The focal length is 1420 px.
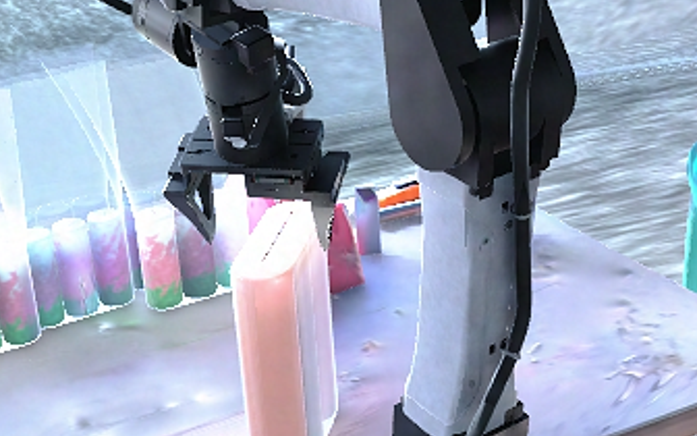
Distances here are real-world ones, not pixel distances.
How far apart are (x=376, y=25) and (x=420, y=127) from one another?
0.076m

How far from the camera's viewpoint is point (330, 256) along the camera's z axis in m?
1.454

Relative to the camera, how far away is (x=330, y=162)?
1.094m

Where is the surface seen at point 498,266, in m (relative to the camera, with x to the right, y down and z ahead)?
(0.091, 0.030, 0.866)

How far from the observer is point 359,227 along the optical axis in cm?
153.4

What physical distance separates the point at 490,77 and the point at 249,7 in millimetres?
217

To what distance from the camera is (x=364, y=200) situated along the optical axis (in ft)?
4.995

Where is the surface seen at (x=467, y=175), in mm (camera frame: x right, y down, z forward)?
(68, -24, 818)

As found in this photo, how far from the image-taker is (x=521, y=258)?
85.9cm

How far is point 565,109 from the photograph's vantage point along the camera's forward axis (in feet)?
2.746

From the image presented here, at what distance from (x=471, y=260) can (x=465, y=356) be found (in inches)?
2.77

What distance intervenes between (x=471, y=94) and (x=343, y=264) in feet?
2.244

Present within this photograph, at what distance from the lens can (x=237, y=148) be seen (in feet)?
3.469

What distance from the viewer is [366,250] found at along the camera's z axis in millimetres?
1546
